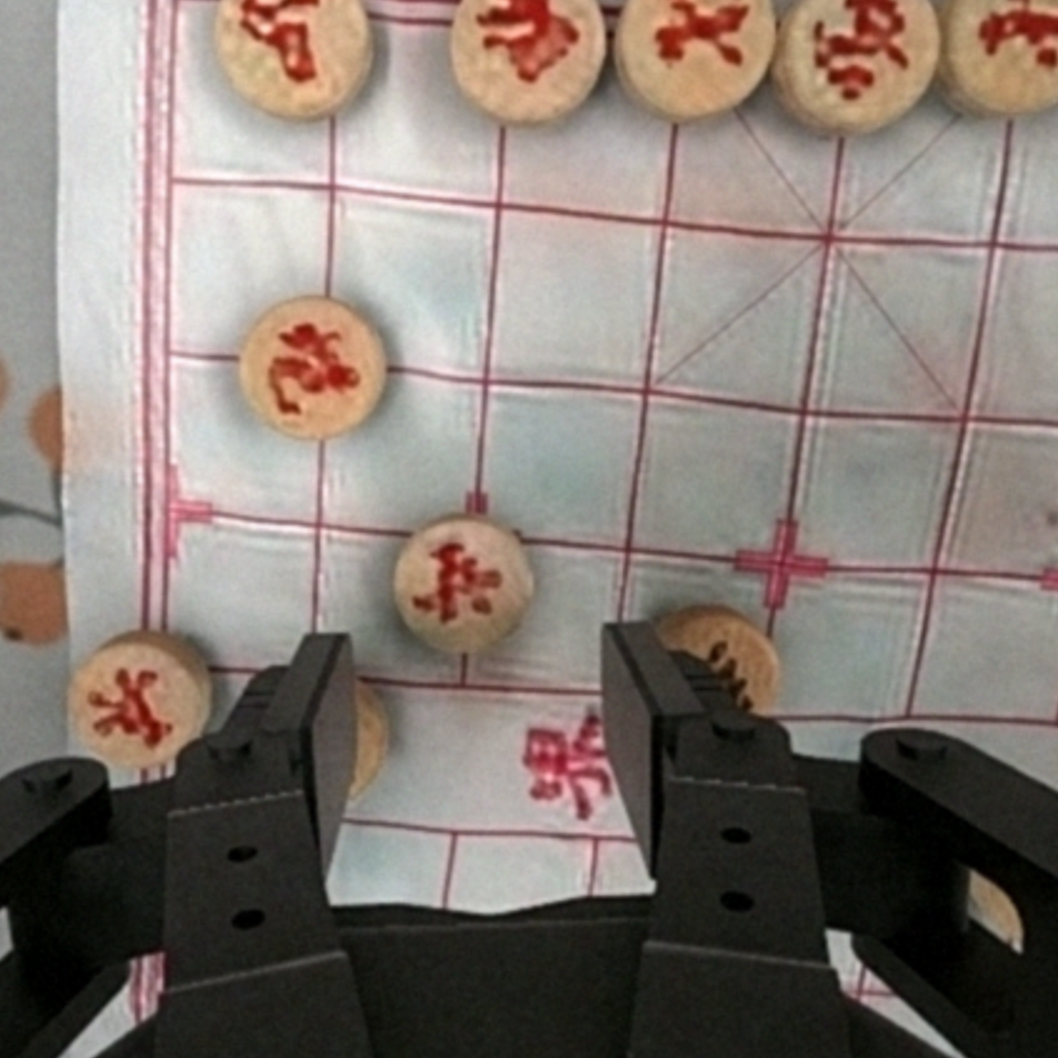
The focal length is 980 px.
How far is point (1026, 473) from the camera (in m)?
0.18
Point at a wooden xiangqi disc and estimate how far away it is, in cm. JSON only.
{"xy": [856, 51], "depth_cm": 15.7}
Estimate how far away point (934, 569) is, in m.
0.18
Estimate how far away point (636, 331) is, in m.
0.17
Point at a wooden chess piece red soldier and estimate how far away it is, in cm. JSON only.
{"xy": [466, 589], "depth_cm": 17.5}
